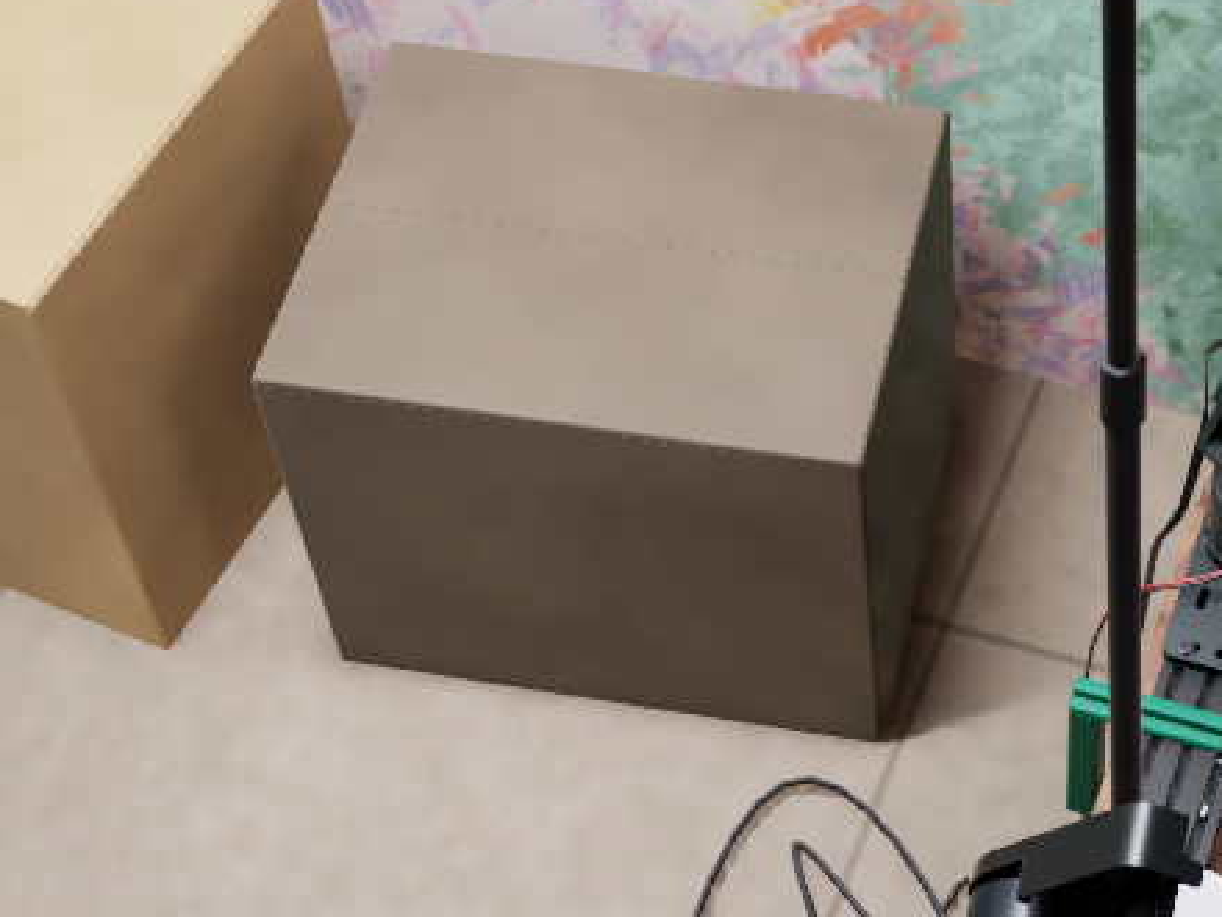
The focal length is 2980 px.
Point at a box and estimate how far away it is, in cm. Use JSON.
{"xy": [612, 448], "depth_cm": 235.6}
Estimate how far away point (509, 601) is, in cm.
256.4
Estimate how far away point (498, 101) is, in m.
2.56
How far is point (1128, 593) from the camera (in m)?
1.45
